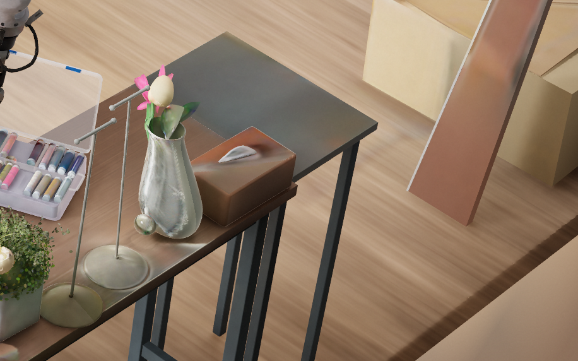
What's the z-distance of the silver vase near x=164, y=193 from the camera?

3.78 m.

Depth estimate for the brown tissue box near x=230, y=166, please.

3.92 m.

what is distance between the brown tissue box near x=230, y=166 and the silver vase near x=164, y=193

0.19 m.

If I'm looking through this camera, how far away is the metal stand near x=82, y=307?

3.66 m.

If I'm looking through this camera, how far away is the point at x=277, y=177?

3.96 m.

Estimate depth: the point at x=223, y=118.

4.16 m.

the depth at the point at x=125, y=274?

3.75 m.

